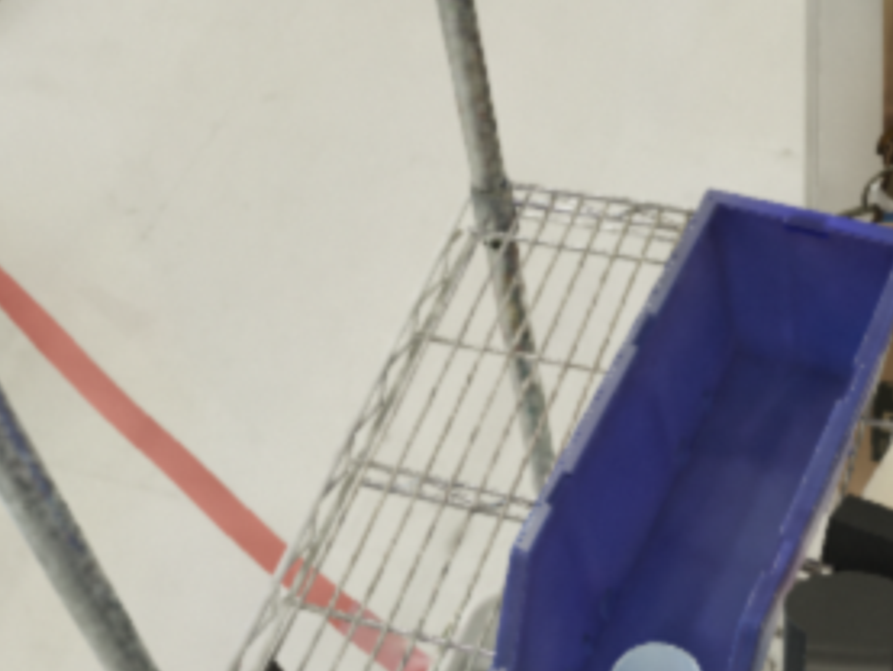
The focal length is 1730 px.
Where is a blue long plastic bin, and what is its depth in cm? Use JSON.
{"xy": [733, 375], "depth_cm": 113.7}
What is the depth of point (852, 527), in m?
0.781
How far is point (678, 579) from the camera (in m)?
1.049
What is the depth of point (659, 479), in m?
1.073
